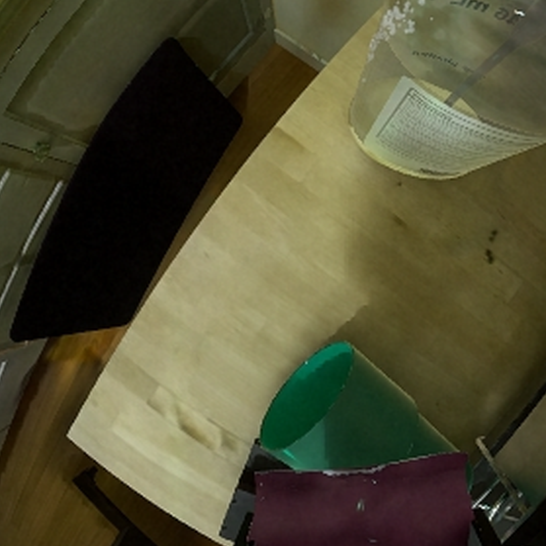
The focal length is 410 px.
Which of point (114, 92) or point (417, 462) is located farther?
point (114, 92)

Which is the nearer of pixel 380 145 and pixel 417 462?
pixel 417 462

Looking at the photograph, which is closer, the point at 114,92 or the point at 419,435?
the point at 419,435

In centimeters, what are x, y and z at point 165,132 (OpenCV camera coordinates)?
(-26.2, -32.2, 89.9)

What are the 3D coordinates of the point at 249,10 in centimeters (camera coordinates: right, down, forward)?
(-8.4, -64.2, 86.3)

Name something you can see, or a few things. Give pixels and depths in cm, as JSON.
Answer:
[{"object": "black rectangular slab", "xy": [79, 278], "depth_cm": 92.4}, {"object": "kitchen cupboard", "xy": [51, 79], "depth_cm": 53.2}, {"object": "clear pump bottle", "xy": [545, 71], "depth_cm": 8.8}]

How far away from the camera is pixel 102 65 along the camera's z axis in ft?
2.019

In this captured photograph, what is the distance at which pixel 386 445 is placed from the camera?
0.212 meters

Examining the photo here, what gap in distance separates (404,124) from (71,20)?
0.559 m

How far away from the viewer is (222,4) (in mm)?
767

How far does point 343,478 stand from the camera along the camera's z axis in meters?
0.131

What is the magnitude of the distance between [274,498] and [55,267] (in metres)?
0.851

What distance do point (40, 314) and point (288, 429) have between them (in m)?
0.804

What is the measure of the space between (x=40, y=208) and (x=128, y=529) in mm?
1141

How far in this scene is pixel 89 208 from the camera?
2.697 ft

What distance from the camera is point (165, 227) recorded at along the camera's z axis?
1.151m

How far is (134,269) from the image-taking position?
1125 mm

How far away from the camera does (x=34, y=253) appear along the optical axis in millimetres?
799
